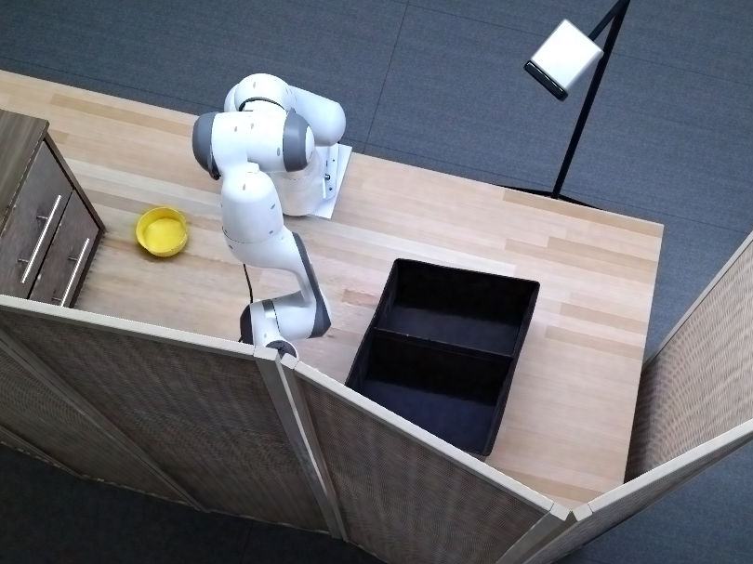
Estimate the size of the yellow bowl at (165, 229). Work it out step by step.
Physical span ≈ 11.7 cm
Edges: (135, 231), (186, 231)
Apparent span = 186 − 135 = 51 px
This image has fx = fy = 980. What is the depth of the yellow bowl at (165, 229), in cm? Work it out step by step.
Depth = focal length × physical span / apparent span = 980 × 11.7 / 51 = 224.8 cm
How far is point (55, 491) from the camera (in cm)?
286.5
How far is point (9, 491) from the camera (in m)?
2.854
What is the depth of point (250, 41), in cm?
346.6
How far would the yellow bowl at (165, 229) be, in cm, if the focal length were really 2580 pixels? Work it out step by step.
Depth = focal length × physical span / apparent span = 2580 × 11.7 / 51 = 591.9 cm
